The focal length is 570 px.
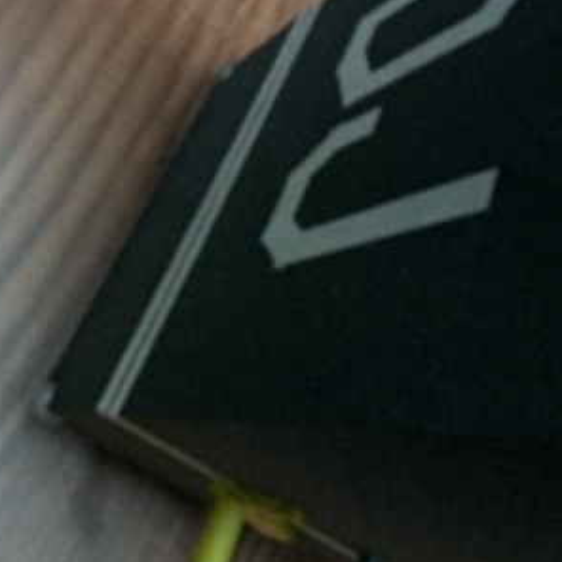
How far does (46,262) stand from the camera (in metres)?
0.165

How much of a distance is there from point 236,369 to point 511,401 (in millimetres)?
47

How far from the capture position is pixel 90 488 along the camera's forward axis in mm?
161

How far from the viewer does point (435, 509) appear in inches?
3.37

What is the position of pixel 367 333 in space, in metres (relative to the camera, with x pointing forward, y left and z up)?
(0.078, -0.011, -0.008)

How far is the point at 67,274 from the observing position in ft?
0.555

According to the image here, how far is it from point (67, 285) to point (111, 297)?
1.8cm

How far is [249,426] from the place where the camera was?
84mm

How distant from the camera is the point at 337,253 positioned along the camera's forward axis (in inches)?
3.72

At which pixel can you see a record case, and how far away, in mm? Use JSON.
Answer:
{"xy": [124, 335], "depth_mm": 136}

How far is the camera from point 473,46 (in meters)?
0.105

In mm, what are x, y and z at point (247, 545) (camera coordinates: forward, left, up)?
(197, 13, -98)

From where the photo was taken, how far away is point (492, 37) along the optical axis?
102 millimetres
